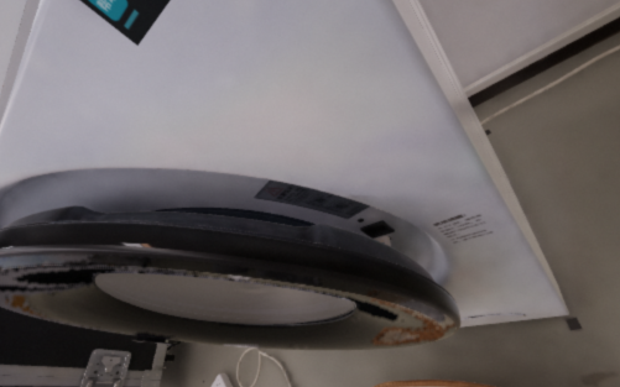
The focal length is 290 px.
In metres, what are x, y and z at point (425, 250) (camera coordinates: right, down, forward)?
(0.117, 0.059, 0.301)

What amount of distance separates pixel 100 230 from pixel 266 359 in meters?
0.90

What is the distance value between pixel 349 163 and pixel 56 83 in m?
0.13

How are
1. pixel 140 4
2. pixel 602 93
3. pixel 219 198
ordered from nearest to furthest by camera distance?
pixel 140 4 → pixel 219 198 → pixel 602 93

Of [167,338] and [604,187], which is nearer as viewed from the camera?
[167,338]

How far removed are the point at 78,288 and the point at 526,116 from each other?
88.8 centimetres

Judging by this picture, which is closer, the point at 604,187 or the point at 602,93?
the point at 604,187

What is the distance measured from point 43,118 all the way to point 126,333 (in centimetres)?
41.8

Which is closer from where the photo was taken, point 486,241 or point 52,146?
point 52,146

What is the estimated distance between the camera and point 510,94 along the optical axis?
0.75 meters

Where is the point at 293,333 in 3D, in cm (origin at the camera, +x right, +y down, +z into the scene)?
(-2.7, 22.8, 46.4)

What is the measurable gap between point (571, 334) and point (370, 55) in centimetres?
62.9

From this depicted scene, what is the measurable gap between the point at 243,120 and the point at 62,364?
3.631ft

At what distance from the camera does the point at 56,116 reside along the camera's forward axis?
0.431 feet

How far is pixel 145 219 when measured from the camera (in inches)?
6.78

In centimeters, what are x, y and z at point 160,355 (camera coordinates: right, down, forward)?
(-54.2, 58.6, 101.1)

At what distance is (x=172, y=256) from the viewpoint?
0.14m

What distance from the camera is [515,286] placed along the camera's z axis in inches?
13.24

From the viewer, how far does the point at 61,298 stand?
0.933 ft

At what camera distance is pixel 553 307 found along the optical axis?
42.6 cm

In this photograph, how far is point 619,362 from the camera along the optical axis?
446 mm

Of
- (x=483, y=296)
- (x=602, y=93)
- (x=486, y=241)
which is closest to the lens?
(x=486, y=241)

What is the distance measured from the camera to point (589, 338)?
0.48 meters
